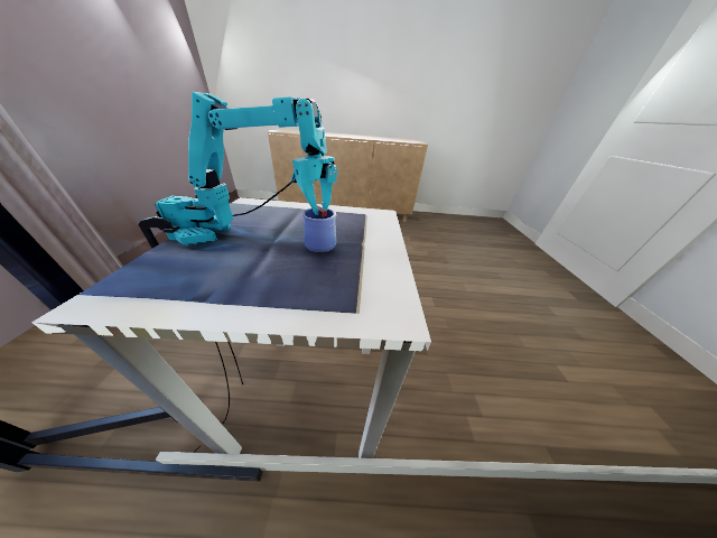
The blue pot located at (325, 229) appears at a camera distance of 41.1 cm.
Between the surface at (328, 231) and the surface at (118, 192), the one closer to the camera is the surface at (328, 231).
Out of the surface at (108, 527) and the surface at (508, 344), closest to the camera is the surface at (108, 527).
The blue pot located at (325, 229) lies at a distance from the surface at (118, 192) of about 187.3 cm.
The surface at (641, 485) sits 73.6 cm from the camera.
